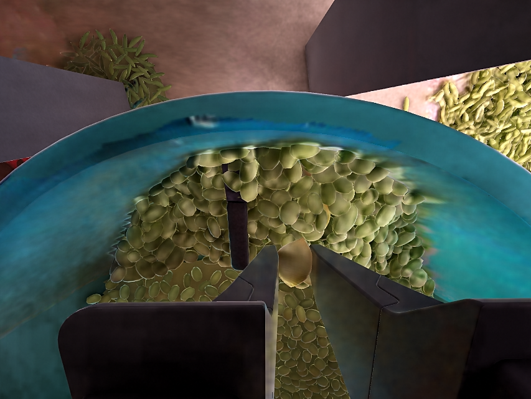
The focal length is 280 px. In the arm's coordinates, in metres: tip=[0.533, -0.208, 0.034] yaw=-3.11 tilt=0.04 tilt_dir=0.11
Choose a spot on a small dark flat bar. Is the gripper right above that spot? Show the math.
Small dark flat bar: at (235, 217)
Where the gripper would land: (279, 205)
Offset right in the picture ≈ -0.029 m
Offset up in the picture ≈ -0.011 m
Picture right, in the arm's axes = (cos(yaw), sin(yaw)) = (cos(-3.11), sin(-3.11)) = (-1.000, -0.032)
Picture up, in the arm's axes = (-sin(yaw), cos(yaw)) = (0.032, -1.000)
Move = offset right · picture right + offset up · picture up = -0.029 · (-1.000, -0.032) + (-0.011) · (0.032, -1.000) = (0.029, 0.012) m
New position = tip + move = (0.533, -0.208) + (0.029, 0.012) = (0.562, -0.196) m
Length of the move = √(0.029² + 0.012²) = 0.031 m
Lined up (within 0.02 m)? 0.031 ≥ 0.02, so no
